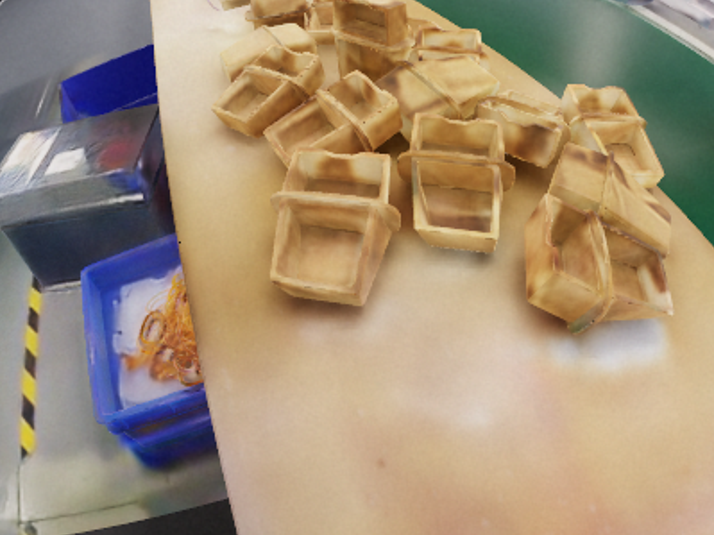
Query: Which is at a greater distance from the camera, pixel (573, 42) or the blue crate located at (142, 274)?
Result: the blue crate located at (142, 274)
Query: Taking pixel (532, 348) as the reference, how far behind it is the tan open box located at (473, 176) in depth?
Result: 5.1 cm
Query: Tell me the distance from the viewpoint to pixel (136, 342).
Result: 89.6 cm
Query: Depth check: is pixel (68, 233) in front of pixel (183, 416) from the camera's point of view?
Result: no
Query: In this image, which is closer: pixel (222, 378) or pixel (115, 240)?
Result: pixel (222, 378)
